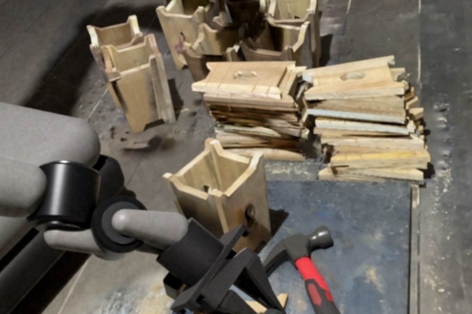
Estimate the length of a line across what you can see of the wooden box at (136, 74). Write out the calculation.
True size: about 15.2 cm
Edge pixels: (129, 46), (148, 123)
Size in pixels = sqrt((148 - 129)^2 + (123 - 46)^2) = 79 px
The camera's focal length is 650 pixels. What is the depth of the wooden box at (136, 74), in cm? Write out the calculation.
Distance from the camera = focal length * true size / size in pixels = 650 * 15.2 / 79 = 125.1 cm
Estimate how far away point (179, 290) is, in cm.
73.6
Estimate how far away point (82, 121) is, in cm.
99.0
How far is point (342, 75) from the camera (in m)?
1.073
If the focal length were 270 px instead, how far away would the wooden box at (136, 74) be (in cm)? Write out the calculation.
Distance from the camera = focal length * true size / size in pixels = 270 * 15.2 / 79 = 51.9 cm
